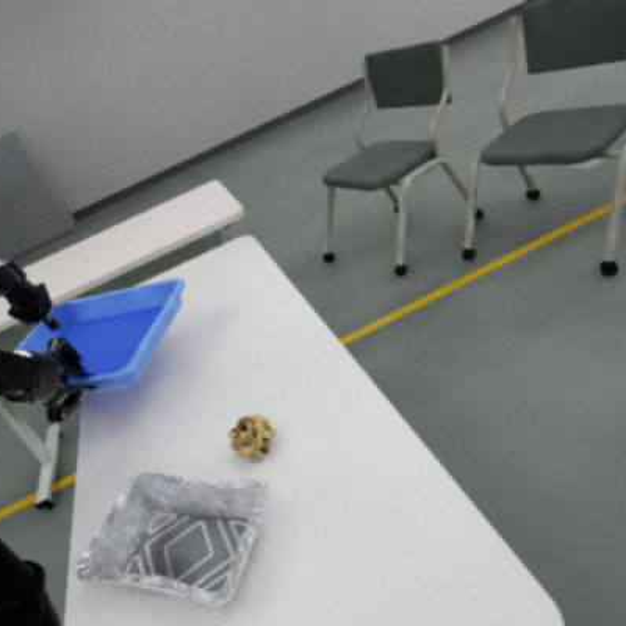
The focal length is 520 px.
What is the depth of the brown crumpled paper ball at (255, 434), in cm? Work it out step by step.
True size: about 6.5 cm
Endpoints: (231, 441), (275, 430)
Size in pixels = sqrt((275 - 231)^2 + (441 - 430)^2) = 45 px
Depth = focal length * true size / size in pixels = 520 * 6.5 / 45 = 75.1 cm
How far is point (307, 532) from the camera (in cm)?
62.2
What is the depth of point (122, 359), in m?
0.972
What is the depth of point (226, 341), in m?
1.047
